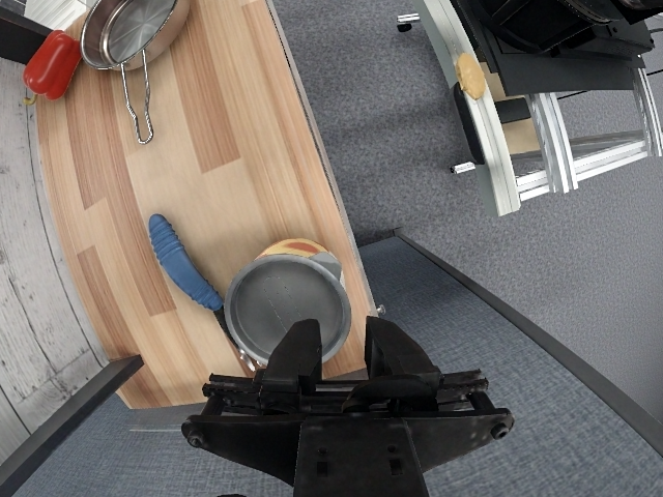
| estimated depth of the orange-tan oval block near 468,83 | 16.7 cm. |
| est. distance the orange-tan oval block near 468,83 to the spot at pixel 321,18 | 76.0 cm. |
| depth reading for the spot at pixel 61,58 | 13.7 cm. |
